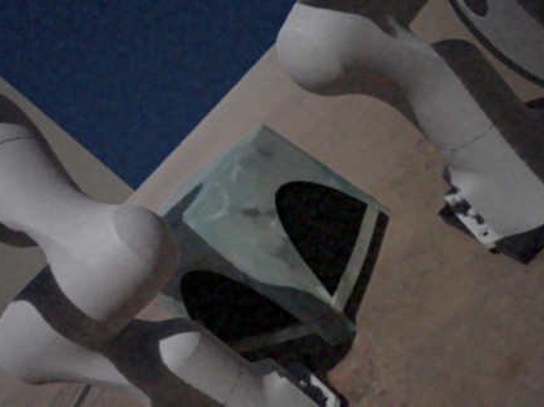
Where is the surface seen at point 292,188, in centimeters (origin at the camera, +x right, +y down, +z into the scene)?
(3.3, -2.4, 93.2)

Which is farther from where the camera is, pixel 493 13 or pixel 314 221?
pixel 314 221

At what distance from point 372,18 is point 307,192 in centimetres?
40.5

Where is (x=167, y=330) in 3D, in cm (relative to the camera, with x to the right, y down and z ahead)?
(-12.2, 14.8, 68.0)

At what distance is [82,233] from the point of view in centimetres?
60.6

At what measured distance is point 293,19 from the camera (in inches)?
23.30

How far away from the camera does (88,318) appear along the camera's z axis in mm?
608

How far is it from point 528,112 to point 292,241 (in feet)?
1.24

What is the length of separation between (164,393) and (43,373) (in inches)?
5.28

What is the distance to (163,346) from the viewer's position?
2.158ft

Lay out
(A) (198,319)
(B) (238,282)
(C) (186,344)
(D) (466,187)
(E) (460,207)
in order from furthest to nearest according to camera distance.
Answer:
(A) (198,319)
(B) (238,282)
(E) (460,207)
(D) (466,187)
(C) (186,344)

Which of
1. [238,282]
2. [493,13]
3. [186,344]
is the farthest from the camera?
[238,282]

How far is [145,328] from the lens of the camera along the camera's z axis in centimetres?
70.0

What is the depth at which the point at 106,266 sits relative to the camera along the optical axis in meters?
0.59

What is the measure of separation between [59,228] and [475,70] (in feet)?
1.57

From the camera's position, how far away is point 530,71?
0.19m

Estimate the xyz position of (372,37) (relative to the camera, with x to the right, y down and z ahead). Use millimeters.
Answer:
(101, -168, 584)

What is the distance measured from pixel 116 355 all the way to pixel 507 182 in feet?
1.60

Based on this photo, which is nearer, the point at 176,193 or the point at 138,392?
the point at 138,392

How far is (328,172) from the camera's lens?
0.98 metres

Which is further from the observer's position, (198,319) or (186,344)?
(198,319)

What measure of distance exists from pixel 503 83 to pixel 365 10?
197mm

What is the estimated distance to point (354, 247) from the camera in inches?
37.03
